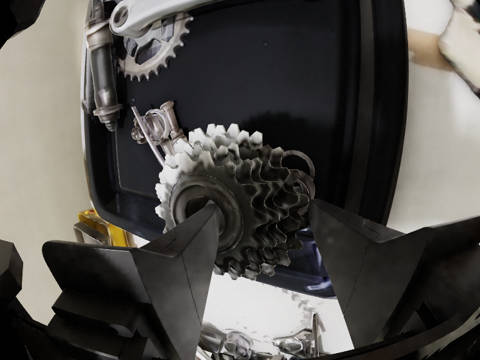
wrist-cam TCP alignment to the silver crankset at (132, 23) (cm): left 10.6, then up 12.9
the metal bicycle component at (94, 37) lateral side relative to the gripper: left
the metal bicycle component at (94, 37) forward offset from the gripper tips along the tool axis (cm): 10.5
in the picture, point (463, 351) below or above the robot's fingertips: below
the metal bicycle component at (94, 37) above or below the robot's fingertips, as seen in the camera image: above
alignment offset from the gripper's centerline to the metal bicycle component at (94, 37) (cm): left 15.6, then up 12.8
